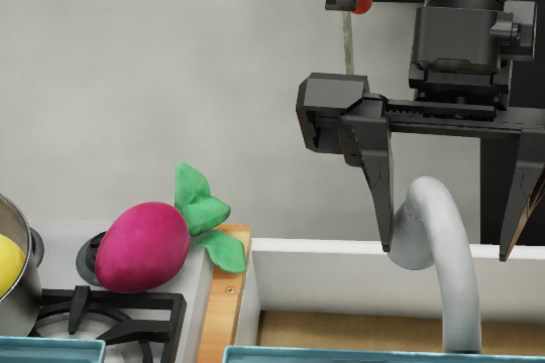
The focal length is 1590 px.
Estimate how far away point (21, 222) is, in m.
1.04
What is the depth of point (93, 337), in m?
1.06
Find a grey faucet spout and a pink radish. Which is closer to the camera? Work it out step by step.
Grey faucet spout: pixel (439, 240), depth ≈ 84.3 cm
Pink radish: pixel (156, 248), depth ≈ 106.3 cm
Compare the depths: 84.3 < 106.3
Closer to the camera: grey faucet spout
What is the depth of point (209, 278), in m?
1.11
